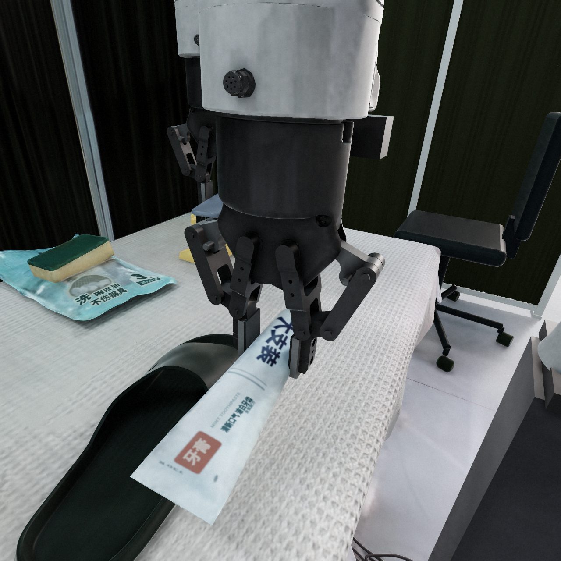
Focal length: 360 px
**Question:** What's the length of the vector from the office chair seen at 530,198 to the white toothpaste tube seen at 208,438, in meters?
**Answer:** 1.489

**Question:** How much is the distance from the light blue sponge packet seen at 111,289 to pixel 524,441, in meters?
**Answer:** 0.582

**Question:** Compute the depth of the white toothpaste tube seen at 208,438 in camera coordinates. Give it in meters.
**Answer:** 0.205

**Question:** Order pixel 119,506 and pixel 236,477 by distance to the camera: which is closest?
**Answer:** pixel 236,477

